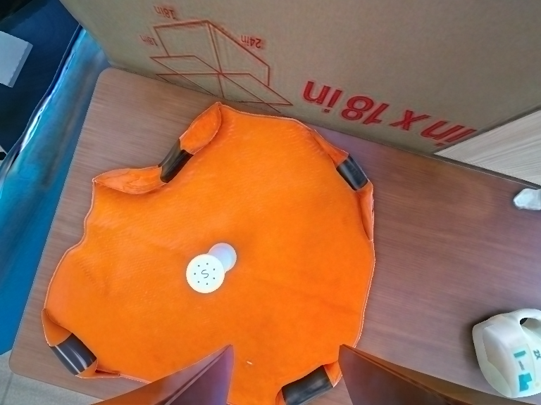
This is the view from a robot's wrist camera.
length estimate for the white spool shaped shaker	5.4 cm
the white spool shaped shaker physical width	2.6 cm
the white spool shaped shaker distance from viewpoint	13.7 cm
